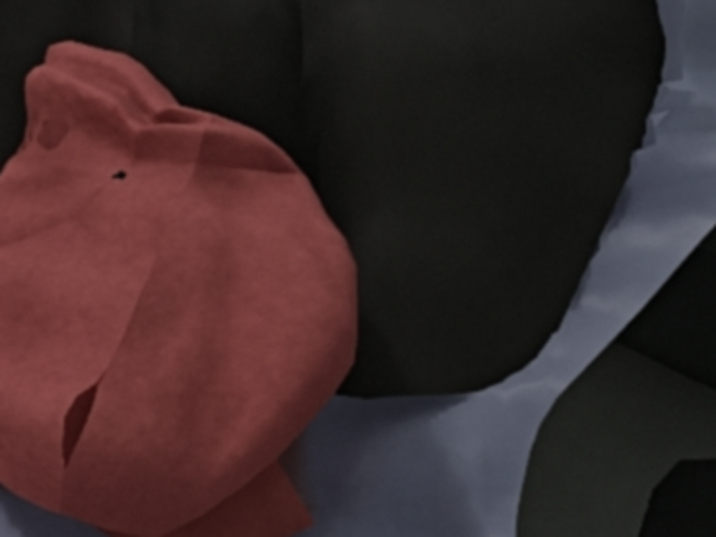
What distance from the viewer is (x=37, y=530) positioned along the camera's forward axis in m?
0.349

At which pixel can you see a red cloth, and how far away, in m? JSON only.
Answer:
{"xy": [181, 272], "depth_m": 0.336}

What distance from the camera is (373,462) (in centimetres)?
38.5

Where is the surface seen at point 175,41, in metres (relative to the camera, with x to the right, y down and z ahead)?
(-0.047, -0.058, 0.380)

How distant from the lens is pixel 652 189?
1.332 ft

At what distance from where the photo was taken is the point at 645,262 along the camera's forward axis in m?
0.403

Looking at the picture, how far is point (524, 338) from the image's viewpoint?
0.400m

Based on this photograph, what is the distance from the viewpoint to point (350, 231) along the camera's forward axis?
39.6cm

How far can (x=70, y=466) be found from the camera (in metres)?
0.312

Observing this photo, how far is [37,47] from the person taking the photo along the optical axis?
15.55 inches

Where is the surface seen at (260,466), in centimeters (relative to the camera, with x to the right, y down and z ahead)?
(-2.1, 4.3, 33.3)
